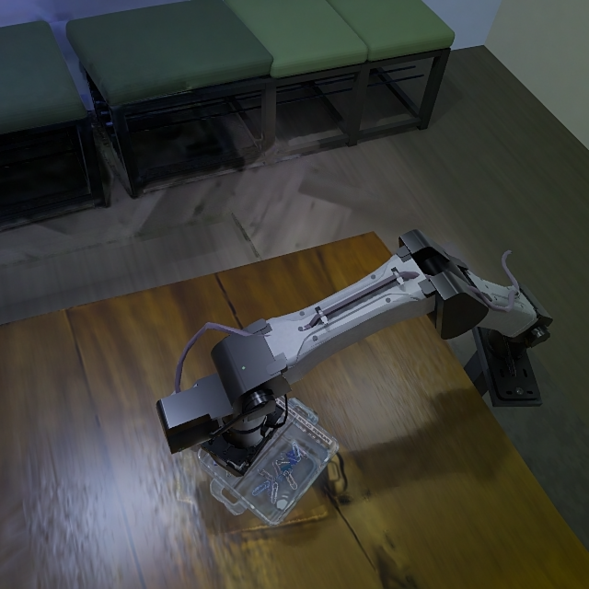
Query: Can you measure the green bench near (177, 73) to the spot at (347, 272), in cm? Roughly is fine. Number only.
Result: 111
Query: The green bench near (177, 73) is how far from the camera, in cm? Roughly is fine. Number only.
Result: 179
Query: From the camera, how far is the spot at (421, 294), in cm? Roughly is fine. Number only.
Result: 58
